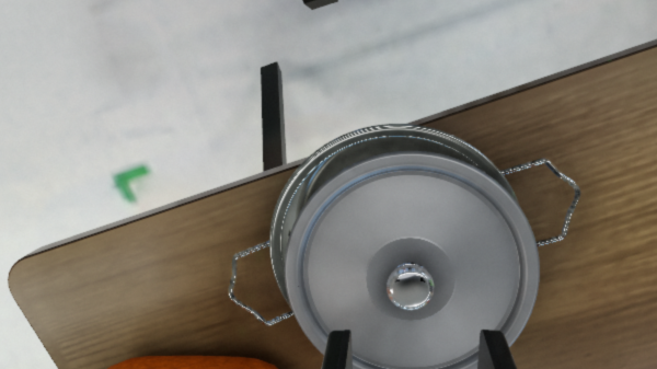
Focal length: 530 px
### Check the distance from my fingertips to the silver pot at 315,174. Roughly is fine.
approximately 10 cm

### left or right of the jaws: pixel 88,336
left

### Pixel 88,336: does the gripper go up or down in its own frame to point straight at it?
down

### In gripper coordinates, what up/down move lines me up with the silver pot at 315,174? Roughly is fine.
up: 3 cm

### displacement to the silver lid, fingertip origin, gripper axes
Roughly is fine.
left: 0 cm, then up: 2 cm, then forward: 5 cm

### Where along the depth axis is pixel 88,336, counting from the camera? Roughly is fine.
approximately 26 cm

